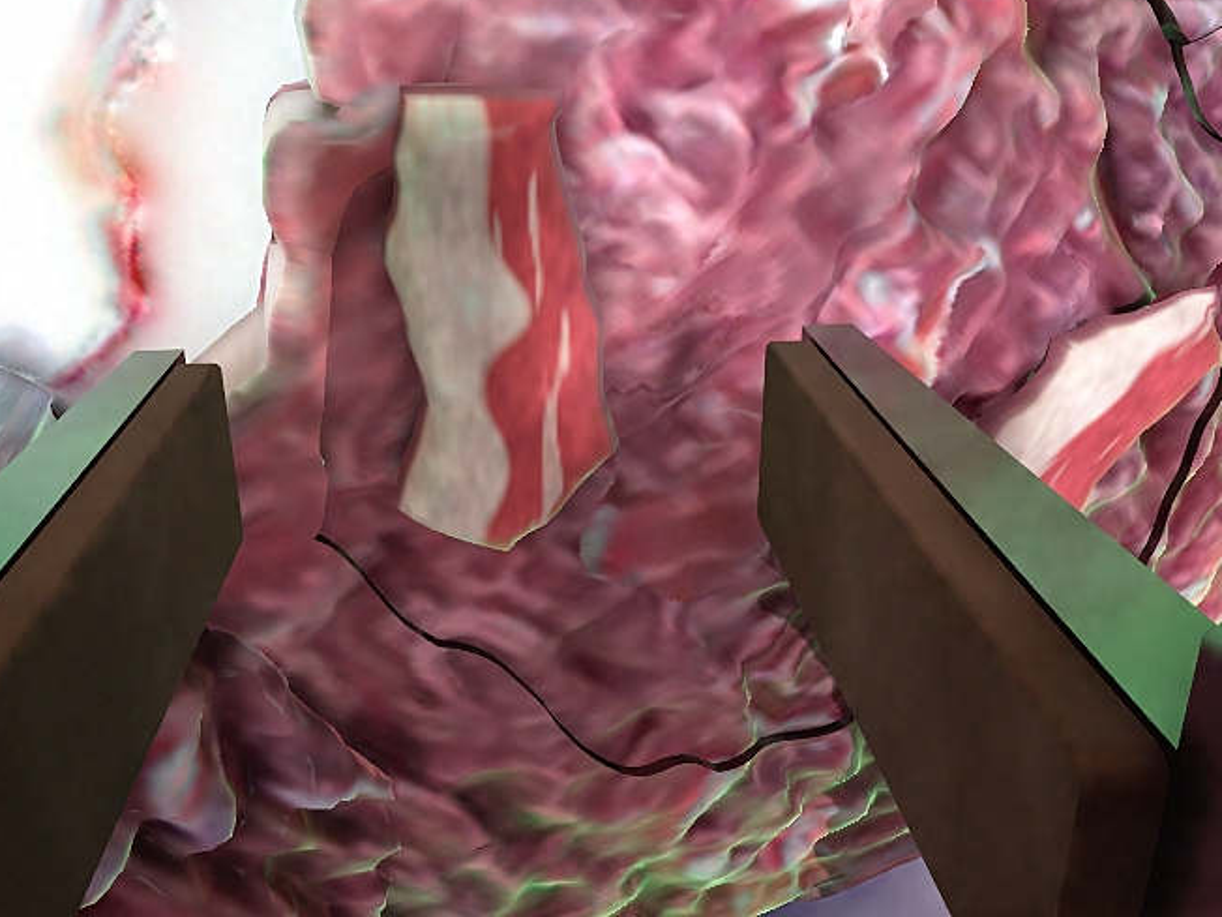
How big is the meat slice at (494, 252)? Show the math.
Actual size ≈ 5.2 cm
Opposite edges: (485, 86), (510, 547)
Size in the image = √((510 - 485)² + (547 - 86)²) = 462 px
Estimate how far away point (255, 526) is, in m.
0.134
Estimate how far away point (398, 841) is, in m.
0.158
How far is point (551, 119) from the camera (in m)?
0.109
